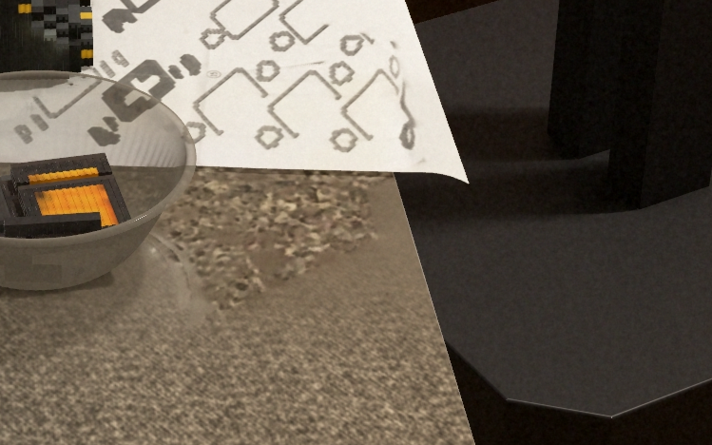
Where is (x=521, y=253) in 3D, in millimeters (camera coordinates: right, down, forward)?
(145, 27, 2378)

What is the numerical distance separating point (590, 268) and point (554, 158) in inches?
6.93

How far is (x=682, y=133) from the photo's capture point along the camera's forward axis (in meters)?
2.421

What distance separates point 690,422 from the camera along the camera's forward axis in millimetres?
2252

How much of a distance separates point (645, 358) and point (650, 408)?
0.196ft

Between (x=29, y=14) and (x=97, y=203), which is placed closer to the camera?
(x=97, y=203)

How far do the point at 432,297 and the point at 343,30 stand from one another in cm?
67.5

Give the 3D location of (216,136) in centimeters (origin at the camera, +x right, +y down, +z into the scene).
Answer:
(-8.1, -5.0, 156.7)

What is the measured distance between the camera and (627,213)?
243.6cm

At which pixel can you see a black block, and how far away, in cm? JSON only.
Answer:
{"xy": [47, 226], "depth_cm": 143.0}

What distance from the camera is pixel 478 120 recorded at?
2556mm

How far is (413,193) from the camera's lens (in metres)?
2.449

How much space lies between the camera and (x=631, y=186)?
244.2 cm

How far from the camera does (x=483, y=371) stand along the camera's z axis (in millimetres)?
2236

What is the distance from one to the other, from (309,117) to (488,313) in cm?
74.0

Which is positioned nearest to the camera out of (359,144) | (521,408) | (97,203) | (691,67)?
(97,203)

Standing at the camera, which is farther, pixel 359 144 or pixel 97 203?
pixel 359 144

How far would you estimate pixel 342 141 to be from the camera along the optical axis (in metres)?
1.569
